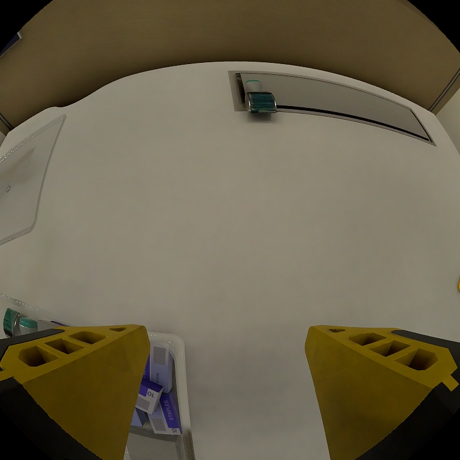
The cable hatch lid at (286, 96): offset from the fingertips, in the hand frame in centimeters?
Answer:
9.3 cm right; 22.5 cm up; 23.6 cm forward
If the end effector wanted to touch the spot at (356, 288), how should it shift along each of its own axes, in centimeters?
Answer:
13.4 cm right; 3.4 cm down; 9.7 cm forward
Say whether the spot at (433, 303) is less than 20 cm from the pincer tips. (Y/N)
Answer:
N
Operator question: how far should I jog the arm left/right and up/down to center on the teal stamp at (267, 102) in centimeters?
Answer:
5.1 cm right; 18.4 cm up
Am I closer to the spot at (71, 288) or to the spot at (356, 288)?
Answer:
The spot at (356, 288)
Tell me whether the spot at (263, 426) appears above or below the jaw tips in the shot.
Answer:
Below
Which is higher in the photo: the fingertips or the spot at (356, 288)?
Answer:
The spot at (356, 288)
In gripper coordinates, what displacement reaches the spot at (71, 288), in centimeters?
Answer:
17.8 cm left; 3.6 cm down; 9.0 cm forward
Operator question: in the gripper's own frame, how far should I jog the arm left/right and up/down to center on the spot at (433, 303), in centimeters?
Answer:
29.0 cm right; 7.4 cm down
